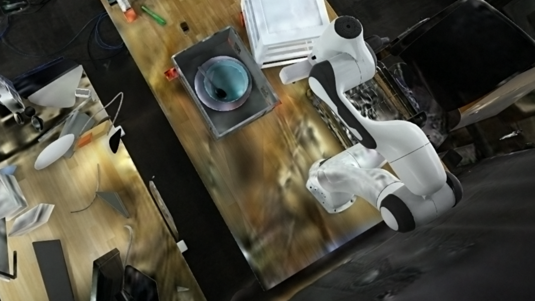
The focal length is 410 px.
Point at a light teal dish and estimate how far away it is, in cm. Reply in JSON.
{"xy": [227, 79], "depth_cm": 179.5}
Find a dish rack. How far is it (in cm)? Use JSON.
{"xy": [387, 75], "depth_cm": 173.3}
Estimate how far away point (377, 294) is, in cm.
114.9
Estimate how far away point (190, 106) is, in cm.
177.0
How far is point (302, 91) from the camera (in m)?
1.805
